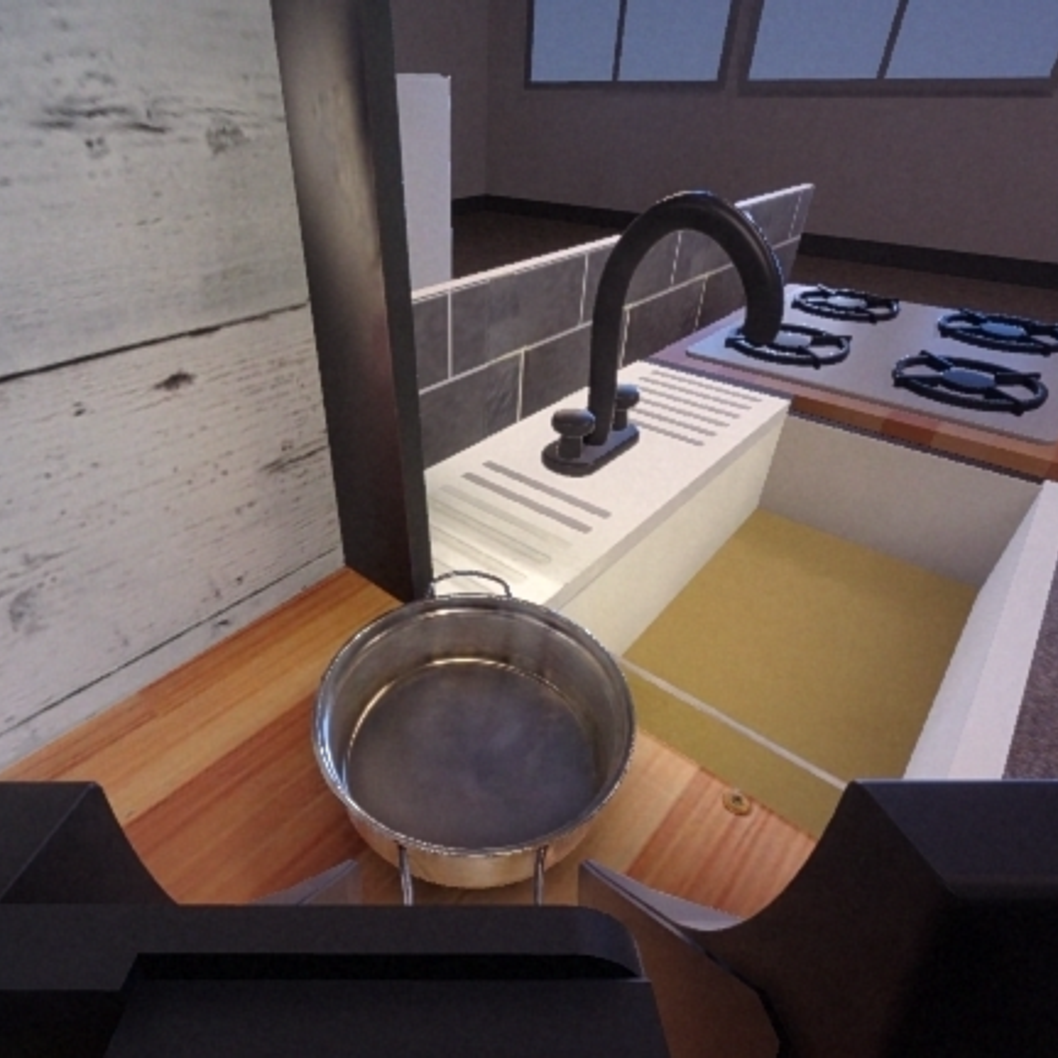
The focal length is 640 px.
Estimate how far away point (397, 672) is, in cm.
23.5
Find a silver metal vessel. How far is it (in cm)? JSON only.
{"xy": [410, 716], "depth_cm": 22.2}
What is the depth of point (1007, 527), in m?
0.39
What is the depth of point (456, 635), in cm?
23.9
